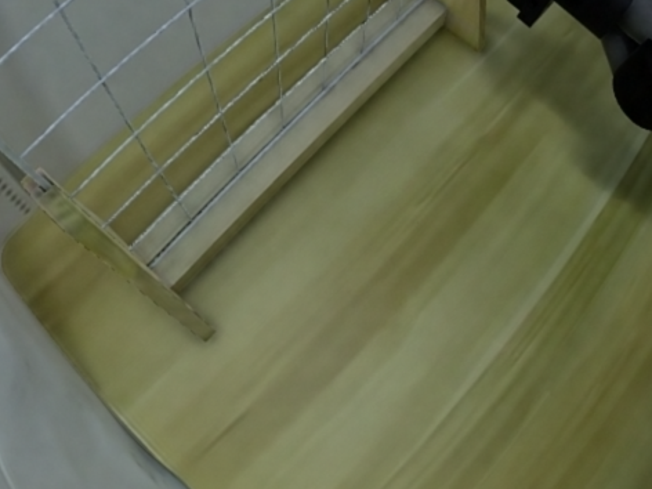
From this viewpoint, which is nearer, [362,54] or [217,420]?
[217,420]

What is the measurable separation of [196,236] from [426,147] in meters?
0.205

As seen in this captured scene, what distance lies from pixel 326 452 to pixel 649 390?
277mm

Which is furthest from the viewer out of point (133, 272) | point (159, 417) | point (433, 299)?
point (433, 299)

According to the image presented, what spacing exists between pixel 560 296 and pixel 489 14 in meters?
0.284

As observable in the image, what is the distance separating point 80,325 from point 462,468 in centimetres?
31.7

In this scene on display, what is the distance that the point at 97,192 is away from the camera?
440mm

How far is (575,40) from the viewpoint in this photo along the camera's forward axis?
0.498m

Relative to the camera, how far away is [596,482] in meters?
0.387

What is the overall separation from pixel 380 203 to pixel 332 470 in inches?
8.38

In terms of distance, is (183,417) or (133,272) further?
(183,417)

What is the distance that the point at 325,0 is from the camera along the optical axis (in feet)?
1.636

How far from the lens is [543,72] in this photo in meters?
0.485

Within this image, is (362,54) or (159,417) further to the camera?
(362,54)

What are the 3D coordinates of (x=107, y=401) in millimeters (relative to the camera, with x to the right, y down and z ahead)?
(-169, 124, 395)

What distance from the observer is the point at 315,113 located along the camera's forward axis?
43.4cm

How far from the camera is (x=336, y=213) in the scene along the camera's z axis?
0.441 meters

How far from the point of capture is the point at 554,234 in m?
0.442

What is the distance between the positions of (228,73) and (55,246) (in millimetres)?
215

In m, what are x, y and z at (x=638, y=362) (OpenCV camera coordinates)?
(0.266, 0.106, 0.414)

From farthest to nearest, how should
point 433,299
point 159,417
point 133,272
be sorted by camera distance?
1. point 433,299
2. point 159,417
3. point 133,272

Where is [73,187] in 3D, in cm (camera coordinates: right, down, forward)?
(-21.8, -4.6, 44.0)

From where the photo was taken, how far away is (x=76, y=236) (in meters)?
0.243
